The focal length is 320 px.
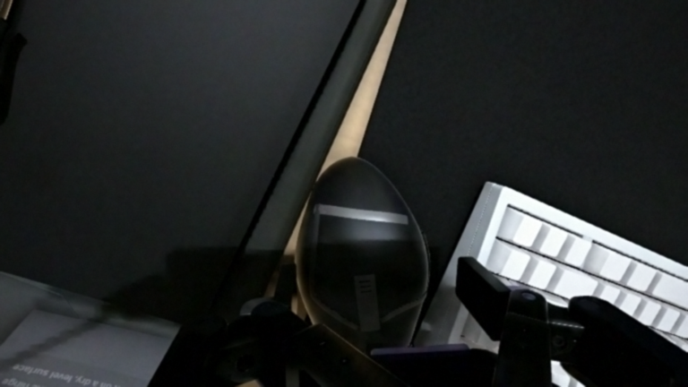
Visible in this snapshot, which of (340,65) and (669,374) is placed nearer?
(669,374)

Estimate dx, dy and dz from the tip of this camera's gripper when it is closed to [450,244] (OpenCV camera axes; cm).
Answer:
(4.9, -0.8, 2.9)

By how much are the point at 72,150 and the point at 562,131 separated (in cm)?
25.2

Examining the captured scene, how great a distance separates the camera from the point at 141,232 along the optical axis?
137 millimetres

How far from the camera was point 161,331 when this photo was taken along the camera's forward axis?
0.162m

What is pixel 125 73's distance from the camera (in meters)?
0.123

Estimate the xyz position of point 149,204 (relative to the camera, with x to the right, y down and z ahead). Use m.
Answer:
(-0.082, 0.005, 0.135)

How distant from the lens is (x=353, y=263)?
14.5 centimetres

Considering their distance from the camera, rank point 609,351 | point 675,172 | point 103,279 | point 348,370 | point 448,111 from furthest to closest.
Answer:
point 675,172
point 448,111
point 103,279
point 609,351
point 348,370

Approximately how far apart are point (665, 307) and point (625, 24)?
0.581 feet

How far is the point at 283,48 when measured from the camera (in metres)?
0.134

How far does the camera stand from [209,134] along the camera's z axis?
0.135 metres

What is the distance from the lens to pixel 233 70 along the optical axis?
13.2cm

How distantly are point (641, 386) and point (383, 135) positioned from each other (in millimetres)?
136

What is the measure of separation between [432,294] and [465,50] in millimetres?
145

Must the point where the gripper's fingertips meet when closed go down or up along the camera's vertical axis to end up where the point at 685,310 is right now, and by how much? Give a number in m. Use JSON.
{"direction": "down", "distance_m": 0.045}

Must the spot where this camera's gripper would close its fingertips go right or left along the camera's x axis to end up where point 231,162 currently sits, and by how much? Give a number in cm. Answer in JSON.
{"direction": "left", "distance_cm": 6.5}

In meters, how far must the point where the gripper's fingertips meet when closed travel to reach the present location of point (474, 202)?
0.076

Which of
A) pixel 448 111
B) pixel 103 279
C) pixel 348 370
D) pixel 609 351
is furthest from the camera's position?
pixel 448 111

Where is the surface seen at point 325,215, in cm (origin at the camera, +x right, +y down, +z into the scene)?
(-0.9, 1.0, 15.3)

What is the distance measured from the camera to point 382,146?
17.7 cm

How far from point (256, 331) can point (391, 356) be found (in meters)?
0.044

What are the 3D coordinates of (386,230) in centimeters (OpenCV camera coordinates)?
(1.9, 1.7, 14.7)

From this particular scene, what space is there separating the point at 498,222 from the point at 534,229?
18 millimetres

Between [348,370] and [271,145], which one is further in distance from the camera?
[271,145]

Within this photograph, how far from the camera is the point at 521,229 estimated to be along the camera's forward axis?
0.170 m

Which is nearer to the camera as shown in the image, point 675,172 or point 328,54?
point 328,54
